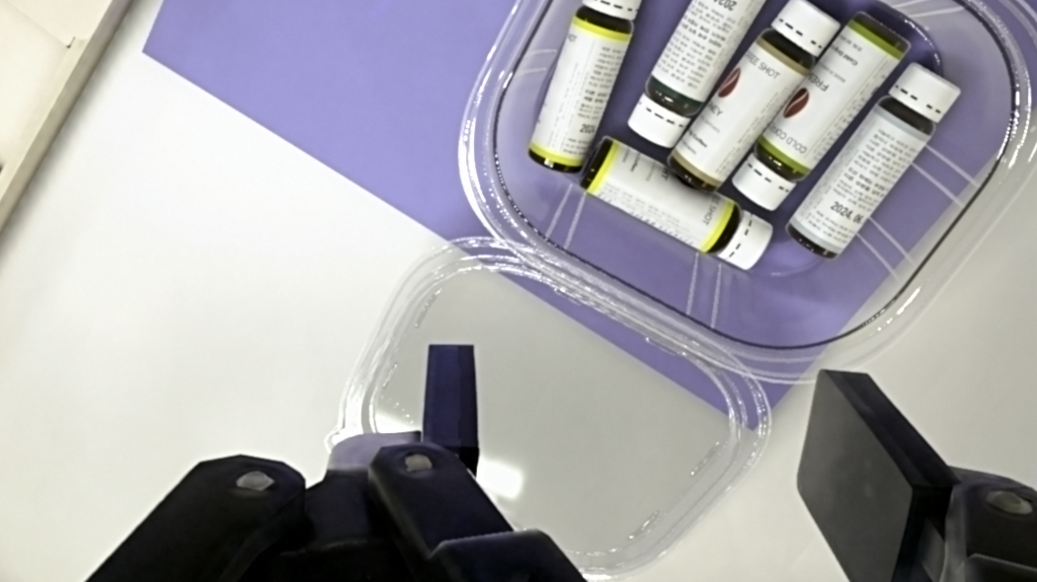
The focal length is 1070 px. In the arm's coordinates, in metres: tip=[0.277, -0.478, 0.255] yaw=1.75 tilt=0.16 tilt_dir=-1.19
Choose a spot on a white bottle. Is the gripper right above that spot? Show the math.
White bottle: pixel (712, 24)
Going straight down, the gripper lands at: (641, 83)
Error right in the image ~ 0.022 m
Error up in the image ~ 0.028 m
Image right, in the arm's axes = (cos(yaw), sin(yaw)) = (cos(1.75), sin(1.75)) = (-0.178, 0.984)
Image up, in the arm's axes = (-sin(yaw), cos(yaw)) = (-0.984, -0.178)
Move = error right * image right + error up * image up = 0.022 * (-0.178, 0.984) + 0.028 * (-0.984, -0.178) = (-0.031, 0.017) m
New position = tip + move = (0.277, -0.478) + (-0.031, 0.017) = (0.246, -0.461) m
Distance to move = sqrt((-0.031)**2 + 0.017**2) = 0.035 m
Lined up (within 0.02 m)? 0.035 >= 0.02, so no
